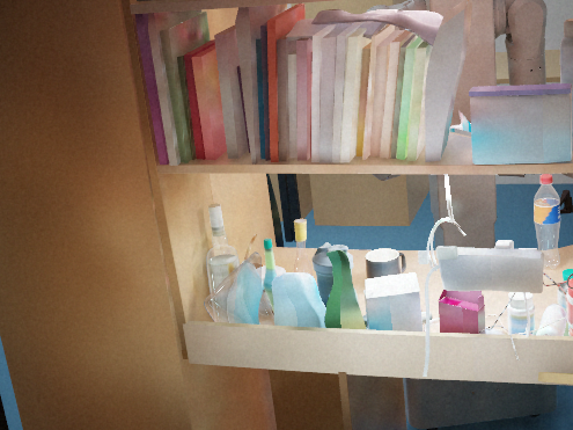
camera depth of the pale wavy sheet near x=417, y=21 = 7 feet
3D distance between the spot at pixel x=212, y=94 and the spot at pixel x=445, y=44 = 2 feet
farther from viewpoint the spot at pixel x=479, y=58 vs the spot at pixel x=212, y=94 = the spot at pixel x=479, y=58
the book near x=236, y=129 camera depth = 7 feet
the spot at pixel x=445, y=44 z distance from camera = 6 feet
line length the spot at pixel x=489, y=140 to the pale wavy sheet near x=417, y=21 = 1 foot
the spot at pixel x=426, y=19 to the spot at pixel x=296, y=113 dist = 1 foot
